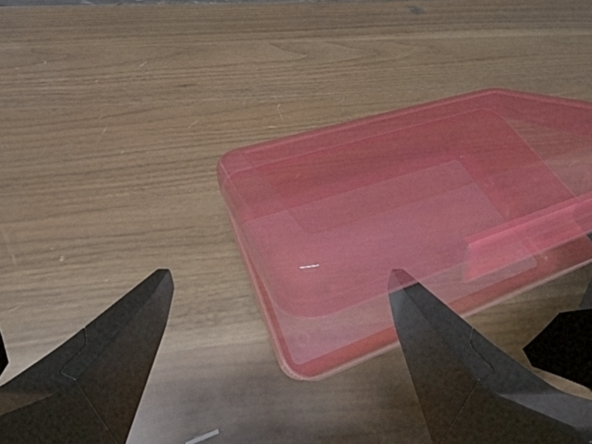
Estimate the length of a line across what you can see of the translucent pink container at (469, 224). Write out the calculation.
True span ≈ 13.4 cm
Endpoints: (426, 102), (497, 303)
Apparent span = √((497 − 426)² + (303 − 102)²) = 213 px
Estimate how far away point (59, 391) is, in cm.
7.1
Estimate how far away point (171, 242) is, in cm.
21.7
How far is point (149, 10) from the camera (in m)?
0.334
